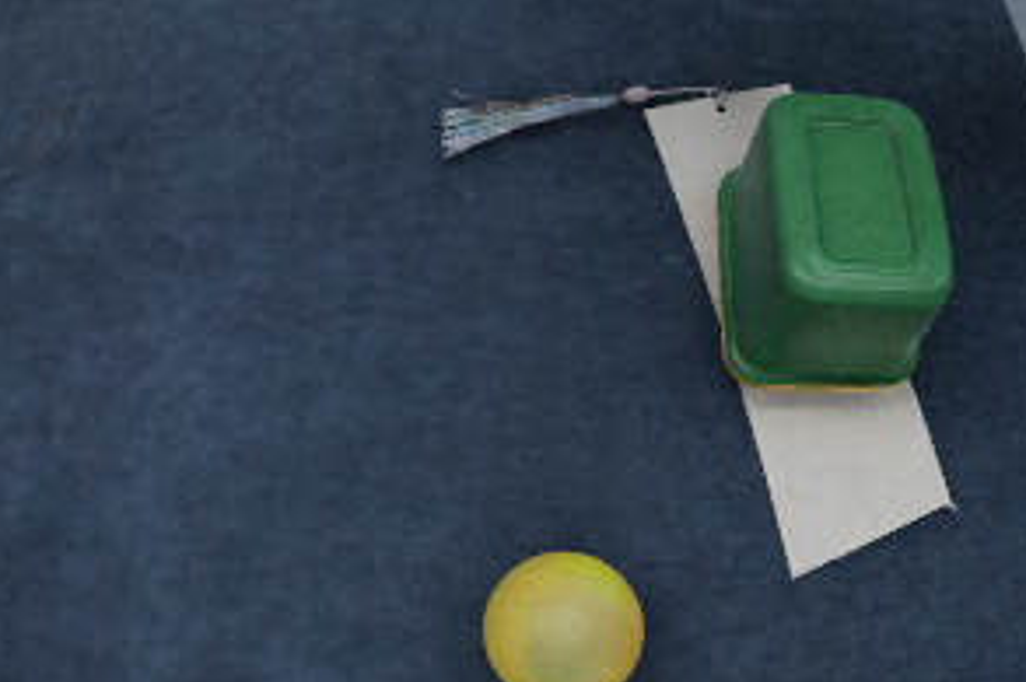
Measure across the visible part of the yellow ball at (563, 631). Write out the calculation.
Real size ≈ 4.8 cm
Endpoints: (484, 631), (644, 631)
Size in the image = 644 − 484 = 160 px
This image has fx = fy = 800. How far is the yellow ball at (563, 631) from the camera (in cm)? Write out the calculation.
Distance from the camera = focal length × real size / size in the image = 800 × 4.8 / 160 = 24.0 cm
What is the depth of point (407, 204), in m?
0.318
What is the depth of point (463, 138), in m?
0.324
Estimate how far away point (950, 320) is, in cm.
29.9
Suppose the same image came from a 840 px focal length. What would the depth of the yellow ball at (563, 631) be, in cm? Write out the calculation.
Distance from the camera = focal length × real size / size in the image = 840 × 4.8 / 160 = 25.2 cm
